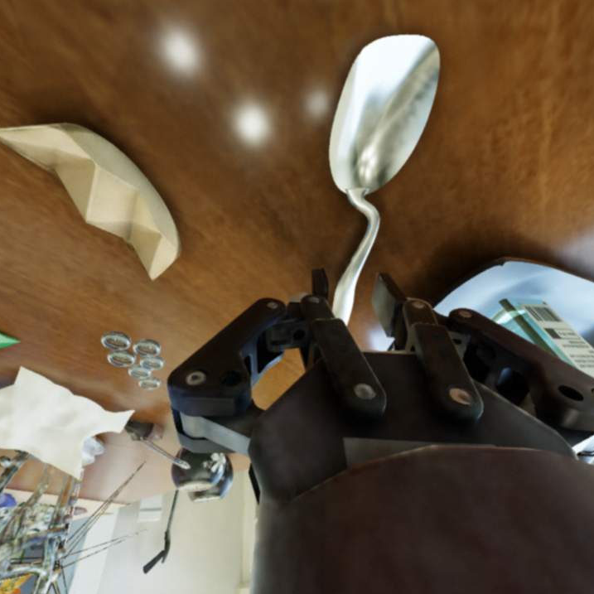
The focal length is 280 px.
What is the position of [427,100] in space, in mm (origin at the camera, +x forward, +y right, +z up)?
(105, 50, 74)

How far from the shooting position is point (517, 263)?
0.15 meters

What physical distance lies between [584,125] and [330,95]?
0.397 ft

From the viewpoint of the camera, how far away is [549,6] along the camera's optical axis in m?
0.10

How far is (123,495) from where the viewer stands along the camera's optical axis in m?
0.60

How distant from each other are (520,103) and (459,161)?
0.03m

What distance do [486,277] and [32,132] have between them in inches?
8.41

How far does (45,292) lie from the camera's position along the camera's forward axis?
17.3 centimetres

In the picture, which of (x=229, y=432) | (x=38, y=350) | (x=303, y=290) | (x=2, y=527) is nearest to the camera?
(x=229, y=432)

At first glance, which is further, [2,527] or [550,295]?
[2,527]

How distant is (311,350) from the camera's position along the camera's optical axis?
4.25 inches

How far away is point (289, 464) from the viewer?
6.3cm

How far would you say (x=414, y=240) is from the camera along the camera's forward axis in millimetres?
169

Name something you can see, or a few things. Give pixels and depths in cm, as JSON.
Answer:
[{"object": "wire star ornament", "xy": [127, 481], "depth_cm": 41.1}, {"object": "tan zigzag strip", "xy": [114, 179], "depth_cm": 10.9}, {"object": "metal spoon", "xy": [365, 150], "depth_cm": 12.6}, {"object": "white crumpled paper", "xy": [46, 408], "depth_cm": 24.7}, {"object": "metal ornament", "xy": [0, 547], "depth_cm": 24.6}]

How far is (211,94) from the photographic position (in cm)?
10.7

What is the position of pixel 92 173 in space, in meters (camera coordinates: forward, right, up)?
(0.105, -0.076, 0.046)

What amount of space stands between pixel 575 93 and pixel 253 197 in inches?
5.78

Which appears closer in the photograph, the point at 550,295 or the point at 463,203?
the point at 463,203
